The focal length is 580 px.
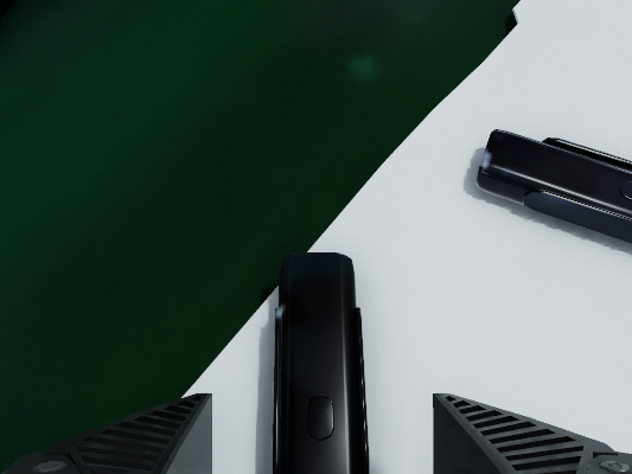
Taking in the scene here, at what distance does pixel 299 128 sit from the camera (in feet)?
0.886

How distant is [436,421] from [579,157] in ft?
0.451

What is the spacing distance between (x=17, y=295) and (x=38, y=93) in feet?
0.351

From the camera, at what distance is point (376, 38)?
0.300 metres

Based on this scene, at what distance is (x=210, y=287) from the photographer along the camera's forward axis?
23.0 cm

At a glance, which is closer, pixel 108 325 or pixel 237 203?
pixel 108 325

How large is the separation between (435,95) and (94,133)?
16.2cm

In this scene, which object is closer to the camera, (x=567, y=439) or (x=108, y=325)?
(x=567, y=439)

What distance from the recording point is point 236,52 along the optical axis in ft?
0.961

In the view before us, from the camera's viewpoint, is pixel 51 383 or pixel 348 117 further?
pixel 348 117

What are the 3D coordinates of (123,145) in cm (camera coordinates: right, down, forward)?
(-8.8, -4.2, 26.3)

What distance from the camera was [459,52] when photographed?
0.297 meters

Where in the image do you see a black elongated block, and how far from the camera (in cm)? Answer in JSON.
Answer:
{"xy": [326, 405], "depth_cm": 18.2}

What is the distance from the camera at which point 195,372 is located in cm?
21.3

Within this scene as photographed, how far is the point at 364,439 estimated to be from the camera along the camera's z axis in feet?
0.583

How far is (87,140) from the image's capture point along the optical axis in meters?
0.264

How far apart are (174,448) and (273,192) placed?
153 millimetres

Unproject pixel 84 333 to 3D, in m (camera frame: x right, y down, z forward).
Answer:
(-0.088, 0.037, 0.219)
